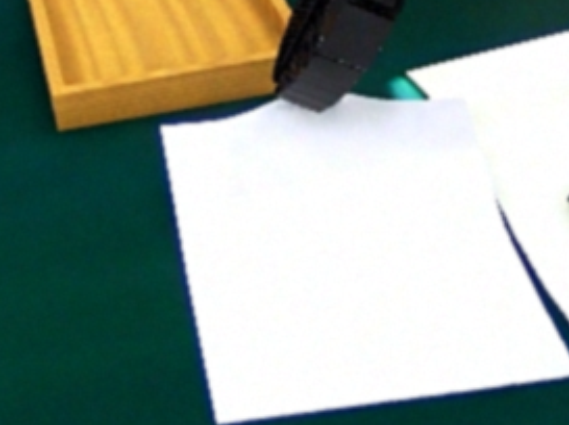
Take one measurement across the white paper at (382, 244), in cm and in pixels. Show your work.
Physical size: about 16.0 cm
Endpoints: (187, 280), (504, 223)
Size in pixels = sqrt((504 - 187)^2 + (280 - 223)^2) = 322 px
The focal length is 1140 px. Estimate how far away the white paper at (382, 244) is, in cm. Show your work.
Distance = focal length * physical size / size in pixels = 1140 * 16.0 / 322 = 56.6 cm
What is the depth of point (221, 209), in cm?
58.6
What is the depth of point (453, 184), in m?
0.580
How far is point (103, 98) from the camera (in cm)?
67.6
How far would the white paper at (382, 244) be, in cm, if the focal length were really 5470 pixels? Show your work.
Distance = focal length * physical size / size in pixels = 5470 * 16.0 / 322 = 271.8 cm
